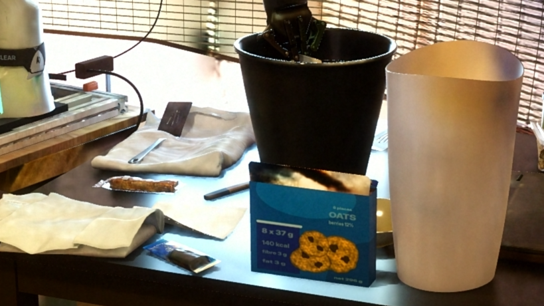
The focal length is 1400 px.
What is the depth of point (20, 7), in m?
2.784
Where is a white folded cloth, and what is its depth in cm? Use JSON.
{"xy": [67, 232], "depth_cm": 223.8}
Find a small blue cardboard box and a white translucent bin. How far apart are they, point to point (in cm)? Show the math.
Small blue cardboard box: pixel (328, 213), depth ≈ 204.7 cm
White translucent bin: pixel (464, 143), depth ≈ 192.2 cm
Gap in the image plane ≈ 20.1 cm
Depth gap = 204.7 - 192.2 = 12.5 cm
Distance = √(gap in the image plane² + depth gap²) = √(20.1² + 12.5²) = 23.7 cm
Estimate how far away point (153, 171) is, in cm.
259.4
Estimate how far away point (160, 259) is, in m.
2.185
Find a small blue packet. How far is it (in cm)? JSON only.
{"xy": [167, 253], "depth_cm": 216.8}
